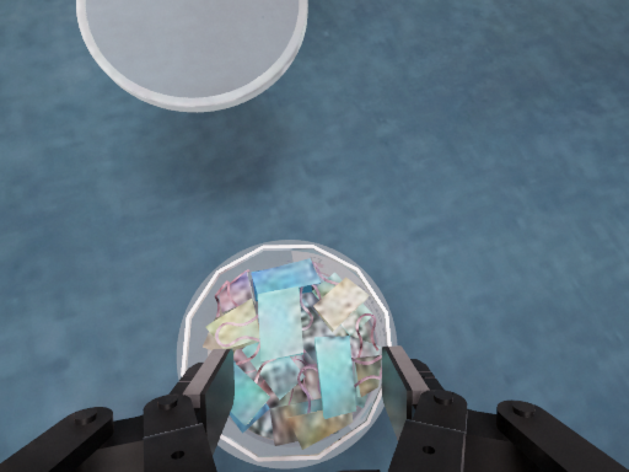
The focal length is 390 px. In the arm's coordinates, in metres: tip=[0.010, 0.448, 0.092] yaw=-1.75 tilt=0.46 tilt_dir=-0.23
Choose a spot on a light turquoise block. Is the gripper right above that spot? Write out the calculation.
Light turquoise block: at (331, 366)
Where the gripper would land: (307, 377)
Gap right in the image ≈ 0.010 m
Gap up in the image ≈ 0.004 m
Image right, in the arm's axes = (cos(yaw), sin(yaw)) = (cos(-1.75), sin(-1.75)) = (-0.178, -0.984)
Image up, in the arm's axes = (-sin(yaw), cos(yaw)) = (0.984, -0.178)
Move = gap right × image right + gap up × image up = 0.010 × (-0.178, -0.984) + 0.004 × (0.984, -0.178) = (0.002, -0.011) m
New position = tip + move = (0.010, 0.448) + (0.002, -0.011) = (0.012, 0.437) m
Distance to move = √(0.002² + (-0.011)²) = 0.011 m
Lined up (within 0.02 m)? 0.011 < 0.02, so yes
